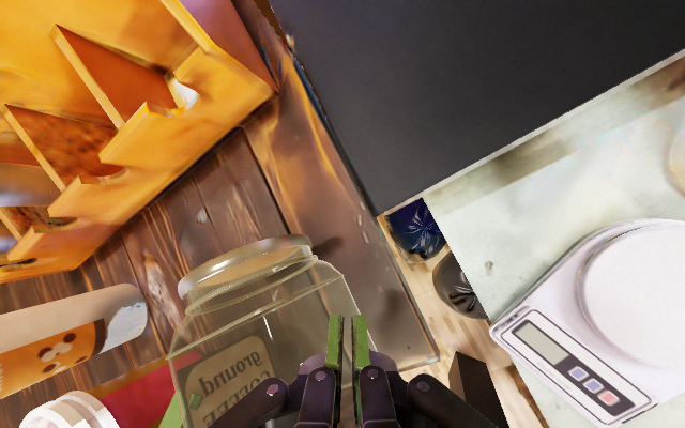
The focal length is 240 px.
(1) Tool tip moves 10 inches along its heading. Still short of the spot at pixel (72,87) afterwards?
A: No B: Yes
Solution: A
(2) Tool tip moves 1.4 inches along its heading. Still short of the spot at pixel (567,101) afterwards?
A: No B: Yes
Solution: B
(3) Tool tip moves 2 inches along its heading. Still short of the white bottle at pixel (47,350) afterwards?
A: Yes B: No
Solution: A
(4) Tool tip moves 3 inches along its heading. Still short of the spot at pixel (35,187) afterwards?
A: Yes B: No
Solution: A
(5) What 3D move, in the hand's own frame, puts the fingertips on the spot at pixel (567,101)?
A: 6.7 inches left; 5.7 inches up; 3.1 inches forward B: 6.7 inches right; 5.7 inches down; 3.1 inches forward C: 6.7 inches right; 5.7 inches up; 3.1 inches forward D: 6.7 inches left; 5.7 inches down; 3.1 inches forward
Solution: C
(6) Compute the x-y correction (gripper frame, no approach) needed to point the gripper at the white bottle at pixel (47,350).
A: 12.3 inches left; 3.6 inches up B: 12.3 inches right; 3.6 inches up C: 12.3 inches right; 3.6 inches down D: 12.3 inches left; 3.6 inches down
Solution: D
